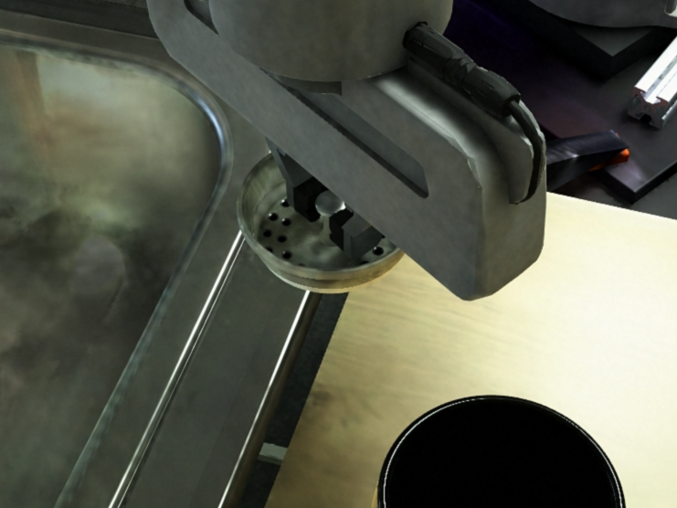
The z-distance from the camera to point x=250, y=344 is 60.4 centimeters.
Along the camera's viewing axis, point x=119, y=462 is 55.9 centimeters out.
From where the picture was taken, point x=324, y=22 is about 39.5 centimeters away.
